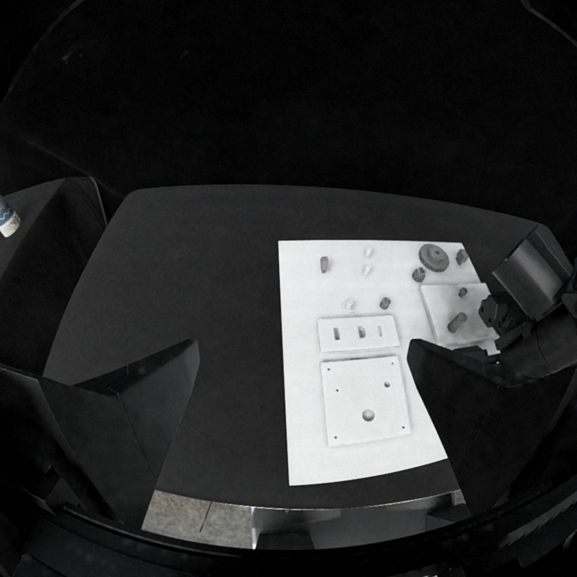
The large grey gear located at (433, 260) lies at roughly 460 mm from the camera.
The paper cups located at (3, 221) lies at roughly 482 mm from the camera.
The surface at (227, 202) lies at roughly 559 mm from the camera.
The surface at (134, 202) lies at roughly 566 mm from the camera.
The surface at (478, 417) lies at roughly 62 mm from the camera.
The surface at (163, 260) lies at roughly 468 mm from the camera.
